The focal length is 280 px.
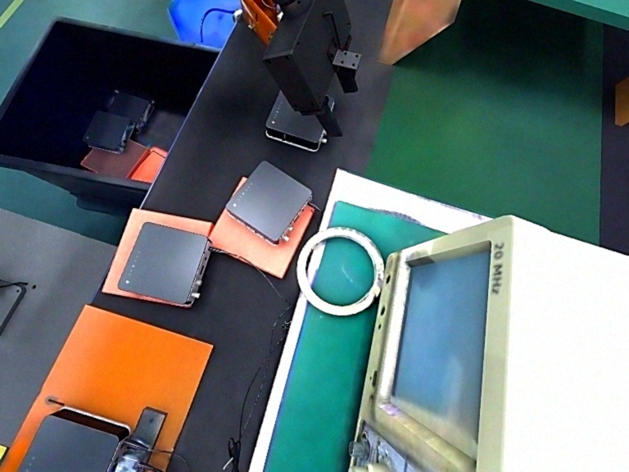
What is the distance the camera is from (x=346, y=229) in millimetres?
310

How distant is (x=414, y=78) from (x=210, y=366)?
2.261 ft

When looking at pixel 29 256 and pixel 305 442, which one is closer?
pixel 305 442

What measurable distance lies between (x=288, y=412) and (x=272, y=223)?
0.267 metres

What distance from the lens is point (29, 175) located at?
3.913ft

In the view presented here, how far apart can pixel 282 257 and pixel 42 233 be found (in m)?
0.837

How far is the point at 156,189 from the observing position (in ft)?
1.635

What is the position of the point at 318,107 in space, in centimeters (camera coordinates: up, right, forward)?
(17.3, 0.5, 37.3)

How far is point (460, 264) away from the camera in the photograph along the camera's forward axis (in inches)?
7.27

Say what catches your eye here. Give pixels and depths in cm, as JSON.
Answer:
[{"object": "dark grey box", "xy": [150, 260], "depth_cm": 42.1}, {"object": "white tape roll", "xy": [377, 272], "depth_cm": 30.0}, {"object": "reddish-brown square slab", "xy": [99, 163], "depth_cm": 82.8}, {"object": "orange board", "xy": [157, 401], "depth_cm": 40.7}, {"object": "tv box", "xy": [100, 131], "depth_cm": 82.2}]

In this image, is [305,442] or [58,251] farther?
[58,251]

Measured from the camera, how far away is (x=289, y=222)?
45.2cm

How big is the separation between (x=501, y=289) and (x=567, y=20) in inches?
37.19

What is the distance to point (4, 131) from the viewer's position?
0.635 metres

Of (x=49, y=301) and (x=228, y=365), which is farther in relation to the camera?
(x=49, y=301)

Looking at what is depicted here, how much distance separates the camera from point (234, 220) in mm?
478

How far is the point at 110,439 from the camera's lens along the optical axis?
1.199 ft

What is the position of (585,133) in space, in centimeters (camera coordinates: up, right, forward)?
(22.0, 58.5, 59.8)
